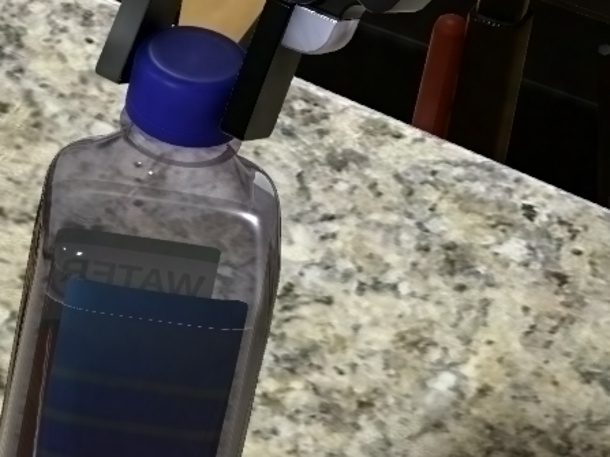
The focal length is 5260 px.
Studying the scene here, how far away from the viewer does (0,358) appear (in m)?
1.726

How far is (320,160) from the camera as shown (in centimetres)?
184.4

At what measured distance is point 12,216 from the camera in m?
1.789

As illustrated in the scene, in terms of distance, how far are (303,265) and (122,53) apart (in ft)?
1.564

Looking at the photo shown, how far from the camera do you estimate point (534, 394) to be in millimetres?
1755

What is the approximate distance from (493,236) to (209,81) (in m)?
0.518

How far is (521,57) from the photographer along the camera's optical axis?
2.058 m

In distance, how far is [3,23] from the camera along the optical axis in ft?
6.171

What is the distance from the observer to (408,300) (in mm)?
1786

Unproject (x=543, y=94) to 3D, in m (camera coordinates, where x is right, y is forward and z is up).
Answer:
(0.127, 2.786, 0.071)

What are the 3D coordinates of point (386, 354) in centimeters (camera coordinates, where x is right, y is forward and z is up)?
(2.7, 176.0, -4.2)

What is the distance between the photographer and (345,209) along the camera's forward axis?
1823 millimetres

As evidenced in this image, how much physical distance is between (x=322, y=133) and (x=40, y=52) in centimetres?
10.5

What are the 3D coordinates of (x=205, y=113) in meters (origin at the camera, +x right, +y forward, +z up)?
(-0.025, 1.316, 0.029)

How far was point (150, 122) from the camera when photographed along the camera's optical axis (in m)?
1.320

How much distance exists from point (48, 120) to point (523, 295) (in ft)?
0.589
